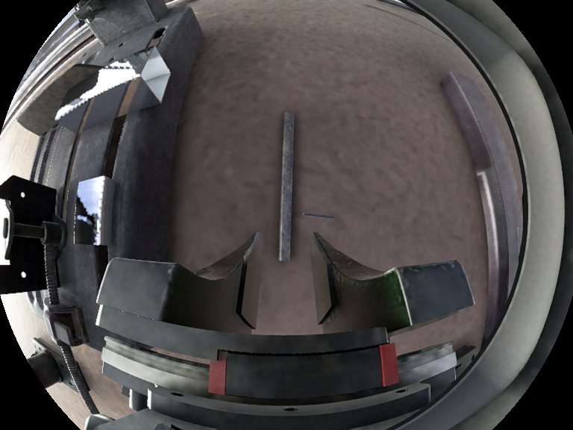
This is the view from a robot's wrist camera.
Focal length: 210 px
Prompt: Am I right that the point at [427, 65] is closer to the camera than the thin gray metal rod @ [288, 128], or not?
(A) Yes
(B) No
Response: (B)

Prompt: please estimate depth for the point at [347, 324]
(A) 66 millimetres
(B) 44 millimetres
Response: (A)

Prompt: Looking at this photo, is the point at [332, 288] or the point at [312, 213] farther from where the picture was taken?
(A) the point at [312, 213]
(B) the point at [332, 288]
Response: (A)

